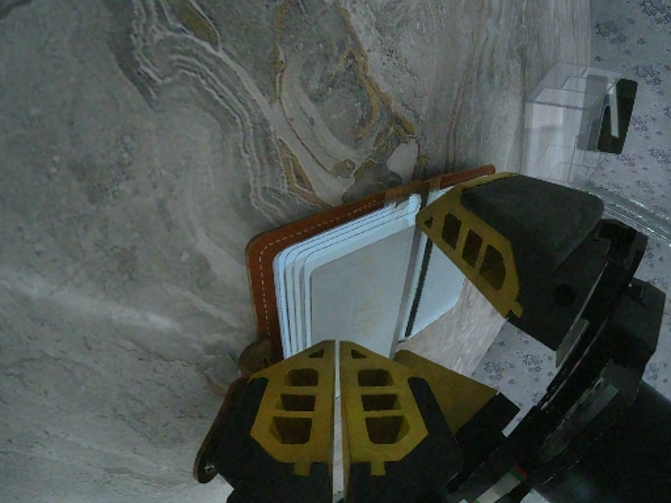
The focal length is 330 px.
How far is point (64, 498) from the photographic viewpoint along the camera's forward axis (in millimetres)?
74

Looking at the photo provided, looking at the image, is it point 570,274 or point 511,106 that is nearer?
point 570,274

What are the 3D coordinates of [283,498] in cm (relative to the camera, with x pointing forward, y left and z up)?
(5.3, 1.0, -4.9)

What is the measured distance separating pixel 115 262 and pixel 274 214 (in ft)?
0.15

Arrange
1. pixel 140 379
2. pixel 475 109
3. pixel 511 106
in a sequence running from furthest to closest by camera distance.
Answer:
pixel 511 106 > pixel 475 109 > pixel 140 379

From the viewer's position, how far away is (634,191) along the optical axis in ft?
1.68

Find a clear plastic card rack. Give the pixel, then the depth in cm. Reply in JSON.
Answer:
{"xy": [552, 153], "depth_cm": 21.2}

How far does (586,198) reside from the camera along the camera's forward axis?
0.09 m

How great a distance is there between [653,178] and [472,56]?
0.64m

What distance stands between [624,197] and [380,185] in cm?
77.5

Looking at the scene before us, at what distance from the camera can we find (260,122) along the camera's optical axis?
0.08 m

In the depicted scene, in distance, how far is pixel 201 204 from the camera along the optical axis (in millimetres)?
77

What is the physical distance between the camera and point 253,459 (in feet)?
0.21

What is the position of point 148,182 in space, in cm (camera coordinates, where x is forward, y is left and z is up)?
(6.5, 4.1, 1.5)

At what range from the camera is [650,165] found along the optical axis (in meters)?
0.42

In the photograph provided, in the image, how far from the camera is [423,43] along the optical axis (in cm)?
10.4

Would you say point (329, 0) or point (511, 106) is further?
point (511, 106)

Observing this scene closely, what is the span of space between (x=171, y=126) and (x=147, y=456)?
11.8 centimetres
